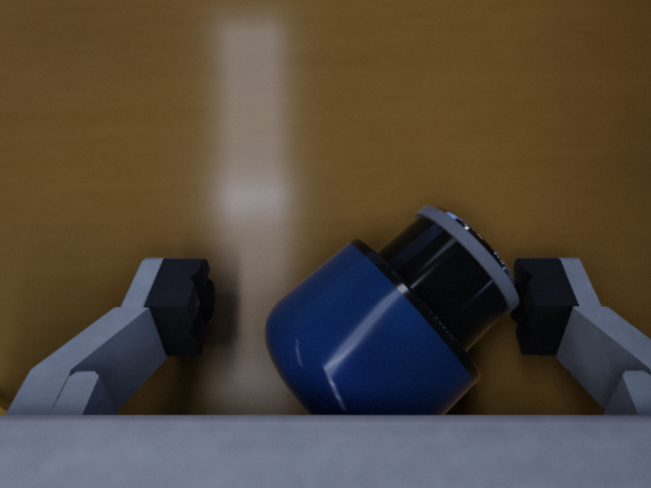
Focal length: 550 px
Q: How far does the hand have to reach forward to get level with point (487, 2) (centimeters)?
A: About 7.1 cm
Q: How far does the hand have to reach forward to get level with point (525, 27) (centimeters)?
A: About 6.4 cm
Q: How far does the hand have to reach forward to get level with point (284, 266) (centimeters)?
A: About 0.9 cm
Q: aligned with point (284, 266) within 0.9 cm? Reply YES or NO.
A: NO
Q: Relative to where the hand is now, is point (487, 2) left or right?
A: Right
